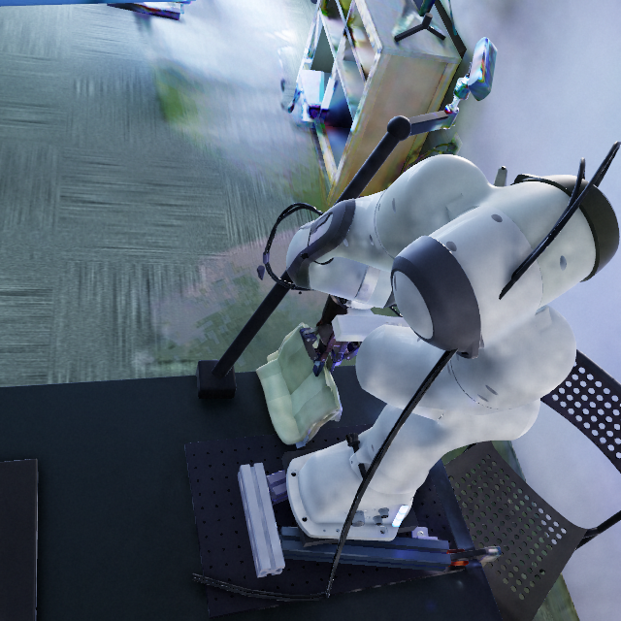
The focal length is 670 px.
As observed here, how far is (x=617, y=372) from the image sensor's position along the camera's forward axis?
1726 millimetres

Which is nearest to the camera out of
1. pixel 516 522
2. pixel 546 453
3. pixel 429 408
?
pixel 429 408

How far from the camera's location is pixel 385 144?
46.54 inches

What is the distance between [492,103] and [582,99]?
47.4cm

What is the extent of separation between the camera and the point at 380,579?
1131 millimetres

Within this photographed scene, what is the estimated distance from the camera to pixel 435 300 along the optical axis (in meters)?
0.571

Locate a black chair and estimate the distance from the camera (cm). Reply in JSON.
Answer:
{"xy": [508, 608], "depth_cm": 148.0}

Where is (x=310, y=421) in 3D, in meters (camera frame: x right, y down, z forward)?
(0.001, 0.198, 1.200)

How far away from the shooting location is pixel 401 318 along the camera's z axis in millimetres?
1116

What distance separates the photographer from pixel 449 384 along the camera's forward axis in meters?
0.753

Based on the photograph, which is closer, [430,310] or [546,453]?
[430,310]

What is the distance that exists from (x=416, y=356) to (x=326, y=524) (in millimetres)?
408

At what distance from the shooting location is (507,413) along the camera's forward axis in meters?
0.876

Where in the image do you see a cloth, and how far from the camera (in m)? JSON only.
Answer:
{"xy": [287, 408], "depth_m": 1.273}

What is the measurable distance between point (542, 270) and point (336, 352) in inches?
25.81

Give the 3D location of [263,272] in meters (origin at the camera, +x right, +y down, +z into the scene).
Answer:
(-0.076, -0.062, 1.085)

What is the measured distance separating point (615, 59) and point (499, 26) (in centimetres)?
62.5

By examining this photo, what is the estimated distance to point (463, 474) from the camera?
166.7 cm

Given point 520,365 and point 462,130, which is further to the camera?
point 462,130
